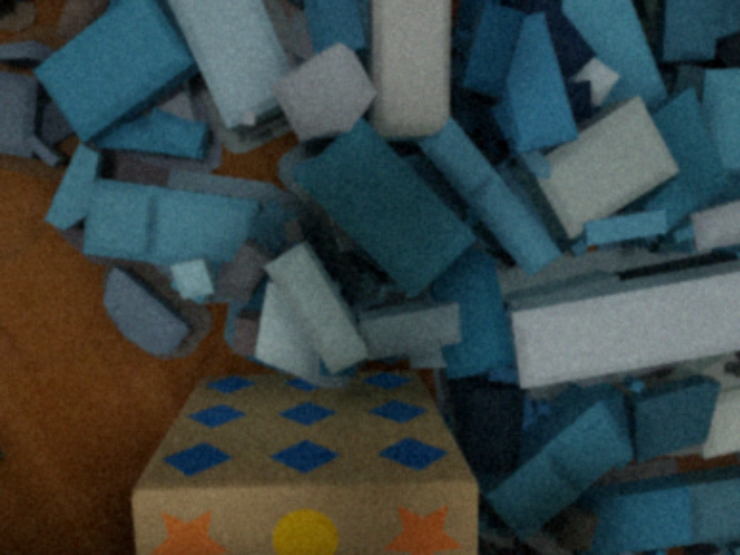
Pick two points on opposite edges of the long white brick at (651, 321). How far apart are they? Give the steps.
Physical span ≈ 1.9 cm
Opposite edges: (644, 277), (659, 363)
Span in the image = √((659 - 644)² + (363 - 277)²) = 87 px
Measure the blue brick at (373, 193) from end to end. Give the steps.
Physical span ≈ 3.3 cm
Opposite edges: (328, 147), (446, 267)
Span in the image = √((446 - 328)² + (267 - 147)²) = 168 px
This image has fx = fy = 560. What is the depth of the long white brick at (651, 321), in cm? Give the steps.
Depth = focal length × physical span / span in the image = 560 × 1.9 / 87 = 12.2 cm
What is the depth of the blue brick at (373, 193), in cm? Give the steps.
Depth = focal length × physical span / span in the image = 560 × 3.3 / 168 = 11.0 cm
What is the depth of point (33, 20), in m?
0.126
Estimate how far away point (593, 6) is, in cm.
11.4
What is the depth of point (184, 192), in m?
0.126
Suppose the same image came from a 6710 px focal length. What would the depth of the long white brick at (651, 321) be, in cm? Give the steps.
Depth = focal length × physical span / span in the image = 6710 × 1.9 / 87 = 146.5 cm
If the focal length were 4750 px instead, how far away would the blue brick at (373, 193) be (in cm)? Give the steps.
Depth = focal length × physical span / span in the image = 4750 × 3.3 / 168 = 93.3 cm
